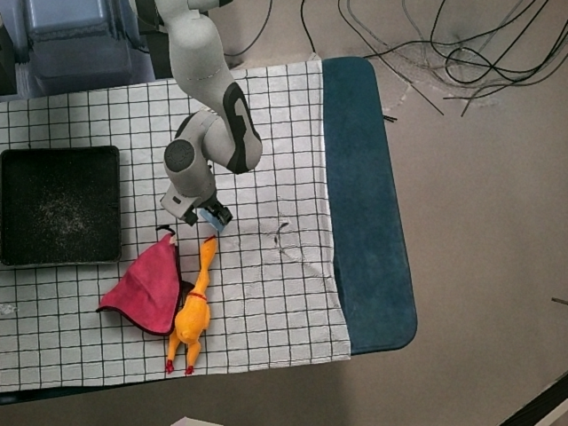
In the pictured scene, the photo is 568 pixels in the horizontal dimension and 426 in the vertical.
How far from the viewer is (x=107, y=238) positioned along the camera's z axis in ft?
12.178

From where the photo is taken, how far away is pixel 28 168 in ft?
12.293

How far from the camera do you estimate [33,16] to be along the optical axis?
3.811 metres

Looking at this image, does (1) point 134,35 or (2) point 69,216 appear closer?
(2) point 69,216

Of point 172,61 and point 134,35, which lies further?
point 134,35

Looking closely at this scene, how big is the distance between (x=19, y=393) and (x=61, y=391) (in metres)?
0.095

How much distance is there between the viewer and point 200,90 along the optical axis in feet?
10.674

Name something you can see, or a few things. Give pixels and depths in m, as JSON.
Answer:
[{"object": "black tray", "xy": [85, 201], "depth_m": 3.732}, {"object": "orange rubber chicken", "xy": [191, 320], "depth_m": 3.610}, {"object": "pink cloth", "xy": [158, 297], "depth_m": 3.659}]

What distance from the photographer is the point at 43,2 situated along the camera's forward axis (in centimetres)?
381.9

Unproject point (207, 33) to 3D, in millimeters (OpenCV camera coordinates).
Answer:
(-153, -357, 3162)

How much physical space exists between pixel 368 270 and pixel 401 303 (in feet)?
0.359

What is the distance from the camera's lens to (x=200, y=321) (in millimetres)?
3622

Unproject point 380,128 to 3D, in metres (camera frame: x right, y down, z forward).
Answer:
(0.229, -0.202, 3.783)

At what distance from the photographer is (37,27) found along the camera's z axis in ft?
12.489

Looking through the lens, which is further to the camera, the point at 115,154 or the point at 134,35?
the point at 134,35

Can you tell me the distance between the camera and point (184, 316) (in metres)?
3.615

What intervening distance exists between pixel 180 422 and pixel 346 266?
1200mm

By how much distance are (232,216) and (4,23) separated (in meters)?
0.975
